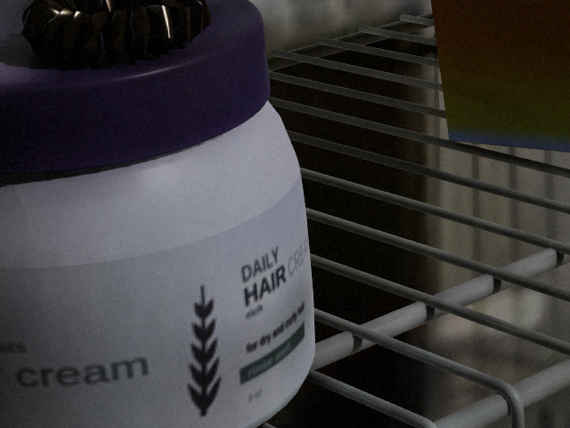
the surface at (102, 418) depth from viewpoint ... 33.9 centimeters.
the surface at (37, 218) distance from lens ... 32.8 centimeters.
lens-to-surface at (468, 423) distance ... 36.9 centimeters.
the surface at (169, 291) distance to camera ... 33.5 centimeters.
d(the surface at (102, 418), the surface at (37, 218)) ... 4.4 centimeters.
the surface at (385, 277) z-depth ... 82.1 centimeters.
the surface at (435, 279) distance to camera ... 84.5 centimeters.
